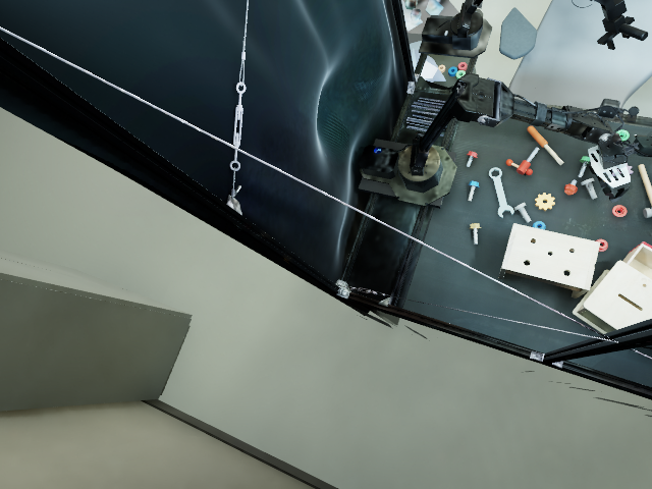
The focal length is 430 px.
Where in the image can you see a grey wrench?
(506, 208)

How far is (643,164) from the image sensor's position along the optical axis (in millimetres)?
1149

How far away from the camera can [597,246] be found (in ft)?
3.362

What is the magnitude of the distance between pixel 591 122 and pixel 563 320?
0.512 m

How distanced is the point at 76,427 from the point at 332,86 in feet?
5.046

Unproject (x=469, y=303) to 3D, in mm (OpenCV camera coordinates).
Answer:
(411, 167, 1204)

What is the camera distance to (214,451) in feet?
6.068

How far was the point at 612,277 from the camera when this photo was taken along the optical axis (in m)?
1.010

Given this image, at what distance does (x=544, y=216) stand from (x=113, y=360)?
5.876ft

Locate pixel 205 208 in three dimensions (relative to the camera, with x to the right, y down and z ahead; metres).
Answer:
(-0.189, -0.057, 0.682)

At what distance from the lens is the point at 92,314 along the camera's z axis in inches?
68.22

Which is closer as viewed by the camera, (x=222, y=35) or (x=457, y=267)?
(x=222, y=35)

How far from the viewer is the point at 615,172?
39.83 inches

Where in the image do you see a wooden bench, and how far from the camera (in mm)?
(515, 249), 1083 mm

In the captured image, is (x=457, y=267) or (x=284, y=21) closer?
(x=284, y=21)

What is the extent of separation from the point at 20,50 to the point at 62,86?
0.046 meters

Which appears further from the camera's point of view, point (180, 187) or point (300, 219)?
point (300, 219)

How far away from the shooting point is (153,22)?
1.694 feet

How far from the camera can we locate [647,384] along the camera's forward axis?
3.338 feet
